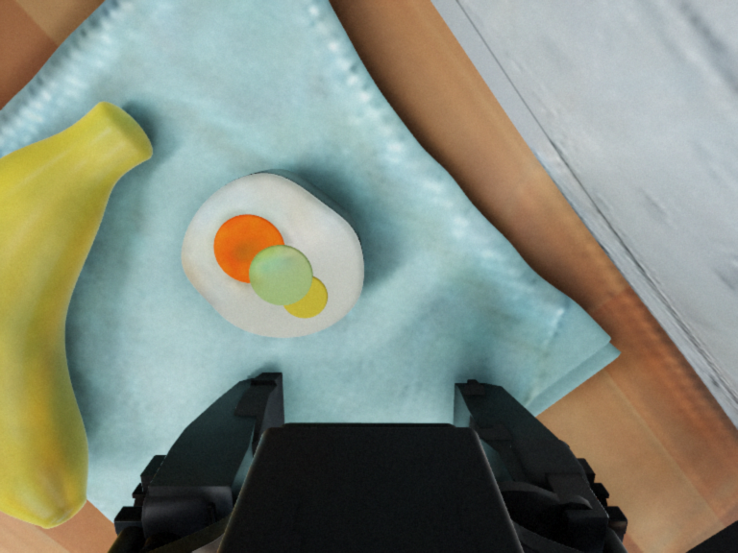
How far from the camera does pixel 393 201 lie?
0.11 m

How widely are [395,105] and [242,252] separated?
5.8 centimetres

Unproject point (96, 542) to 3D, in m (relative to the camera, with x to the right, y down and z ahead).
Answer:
(-0.093, 0.091, 0.145)

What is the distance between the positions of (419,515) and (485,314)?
82 mm

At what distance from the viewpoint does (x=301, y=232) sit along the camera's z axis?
0.09 meters

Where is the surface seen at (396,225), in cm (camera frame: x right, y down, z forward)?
(0.7, -1.3, 10.9)

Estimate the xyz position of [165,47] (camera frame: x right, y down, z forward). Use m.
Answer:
(-0.045, -0.051, 0.095)

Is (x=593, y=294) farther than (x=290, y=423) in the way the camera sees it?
Yes

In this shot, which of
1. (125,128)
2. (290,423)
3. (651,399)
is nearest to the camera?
(290,423)

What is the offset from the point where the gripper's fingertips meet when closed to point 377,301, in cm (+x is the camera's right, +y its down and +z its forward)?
(0.2, -3.1, -1.2)

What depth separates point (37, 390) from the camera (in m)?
0.10

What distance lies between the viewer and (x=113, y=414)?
12.1cm

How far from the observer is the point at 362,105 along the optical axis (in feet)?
0.32

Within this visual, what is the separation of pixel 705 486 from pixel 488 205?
128 millimetres

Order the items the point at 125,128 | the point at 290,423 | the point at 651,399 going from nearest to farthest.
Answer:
the point at 290,423
the point at 125,128
the point at 651,399

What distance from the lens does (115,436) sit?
0.12m

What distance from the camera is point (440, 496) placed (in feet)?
0.14

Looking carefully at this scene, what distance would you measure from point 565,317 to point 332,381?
0.223 feet

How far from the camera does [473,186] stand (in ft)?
0.39

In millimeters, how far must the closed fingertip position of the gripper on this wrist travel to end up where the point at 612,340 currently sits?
78

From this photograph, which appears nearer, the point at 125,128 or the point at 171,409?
the point at 125,128

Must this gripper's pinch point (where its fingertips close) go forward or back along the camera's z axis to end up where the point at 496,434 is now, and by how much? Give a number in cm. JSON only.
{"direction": "back", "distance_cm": 3.5}

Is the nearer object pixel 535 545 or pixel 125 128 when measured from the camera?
pixel 535 545

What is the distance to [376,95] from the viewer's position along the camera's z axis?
0.10 m

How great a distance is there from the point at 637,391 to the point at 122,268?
0.517ft

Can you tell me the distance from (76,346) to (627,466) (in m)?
0.17

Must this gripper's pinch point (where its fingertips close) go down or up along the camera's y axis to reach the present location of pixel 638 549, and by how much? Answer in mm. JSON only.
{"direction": "down", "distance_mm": 61}
